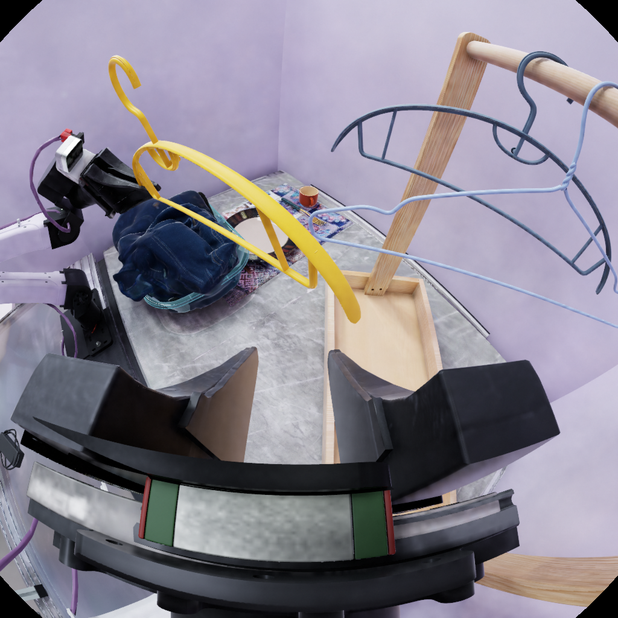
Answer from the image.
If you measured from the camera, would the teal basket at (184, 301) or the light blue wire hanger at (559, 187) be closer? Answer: The light blue wire hanger.
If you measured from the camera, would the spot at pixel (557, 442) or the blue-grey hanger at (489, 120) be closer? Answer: The blue-grey hanger at (489, 120).
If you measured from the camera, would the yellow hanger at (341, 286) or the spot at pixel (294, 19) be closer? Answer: The yellow hanger at (341, 286).
